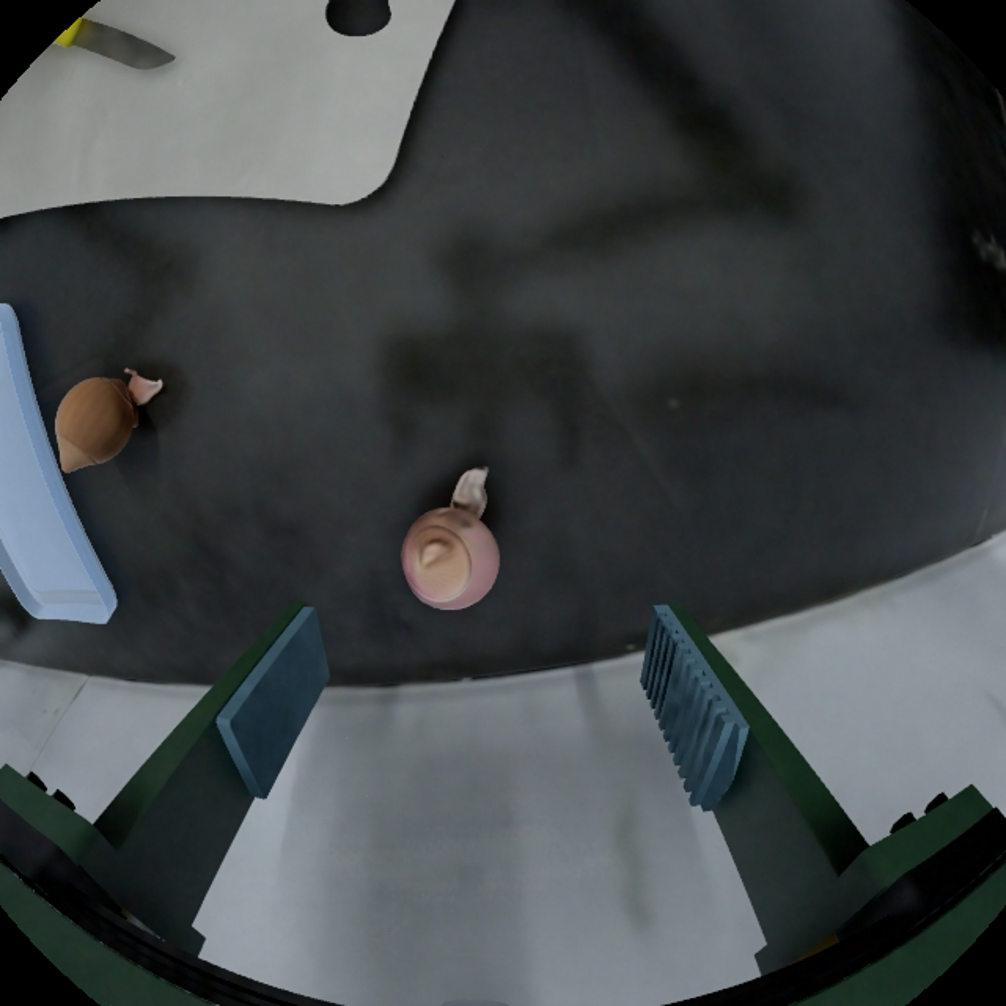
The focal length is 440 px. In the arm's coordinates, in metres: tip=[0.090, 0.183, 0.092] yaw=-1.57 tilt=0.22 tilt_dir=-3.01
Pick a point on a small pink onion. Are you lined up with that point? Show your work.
Small pink onion: pixel (439, 566)
Where the gripper would land: (484, 548)
Offset right in the picture: about -0.014 m
Offset up in the picture: about -0.001 m
Picture right, in the arm's axes = (cos(yaw), sin(yaw)) = (cos(-1.57), sin(-1.57)) = (0.001, -1.000)
Picture up, in the arm's axes = (-sin(yaw), cos(yaw)) = (1.000, 0.001)
Move = offset right * picture right + offset up * picture up = -0.014 * (0.001, -1.000) + (-0.001) * (1.000, 0.001) = (-0.001, 0.014) m
New position = tip + move = (0.090, 0.183) + (-0.001, 0.014) = (0.089, 0.197) m
Length of the move = sqrt((-0.001)^2 + 0.014^2) = 0.014 m
Lined up (within 0.02 m)? 0.014 < 0.02, so yes
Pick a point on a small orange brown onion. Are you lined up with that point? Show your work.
Small orange brown onion: pixel (90, 433)
Where the gripper would land: (484, 548)
Offset right in the picture: about -0.145 m
Offset up in the picture: about 0.054 m
Picture right, in the arm's axes = (cos(yaw), sin(yaw)) = (cos(-1.57), sin(-1.57)) = (0.001, -1.000)
Picture up, in the arm's axes = (-sin(yaw), cos(yaw)) = (1.000, 0.001)
Move = offset right * picture right + offset up * picture up = -0.145 * (0.001, -1.000) + 0.054 * (1.000, 0.001) = (0.054, 0.145) m
New position = tip + move = (0.090, 0.183) + (0.054, 0.145) = (0.144, 0.328) m
Length of the move = sqrt(0.054^2 + 0.145^2) = 0.155 m
Lined up (within 0.02 m)? 0.155 >= 0.02, so no
